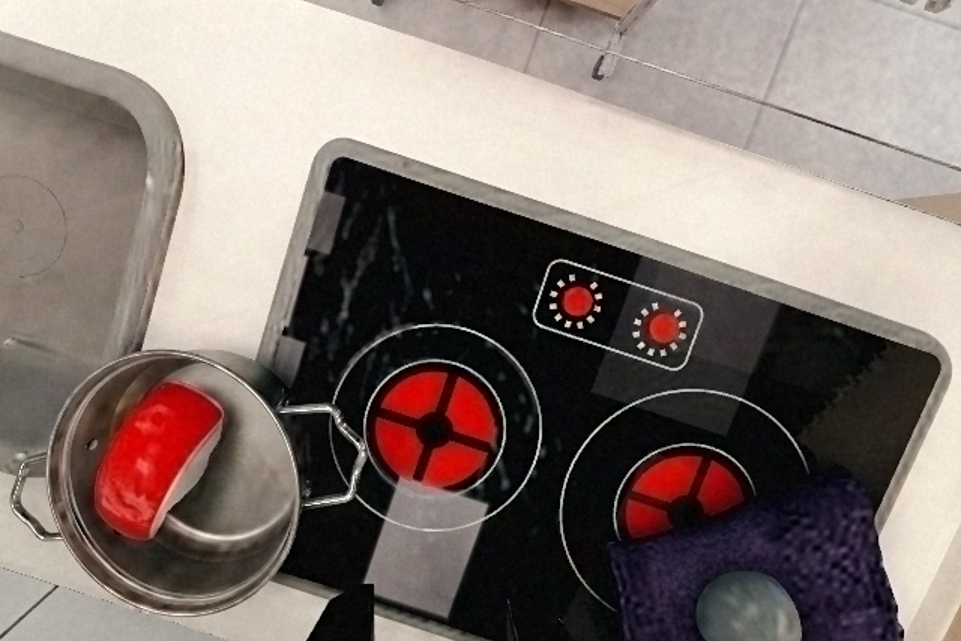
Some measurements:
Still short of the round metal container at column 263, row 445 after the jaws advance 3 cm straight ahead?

yes

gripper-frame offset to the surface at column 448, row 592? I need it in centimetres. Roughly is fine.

right: 1 cm, down: 4 cm and forward: 7 cm

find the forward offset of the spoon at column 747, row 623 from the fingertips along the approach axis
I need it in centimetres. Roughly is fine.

approx. 4 cm

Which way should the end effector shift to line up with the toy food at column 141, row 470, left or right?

left

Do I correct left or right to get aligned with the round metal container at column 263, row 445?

left

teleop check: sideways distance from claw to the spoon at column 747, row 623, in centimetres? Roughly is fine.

right: 12 cm

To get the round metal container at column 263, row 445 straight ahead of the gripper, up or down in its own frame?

up

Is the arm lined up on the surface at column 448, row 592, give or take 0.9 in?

no

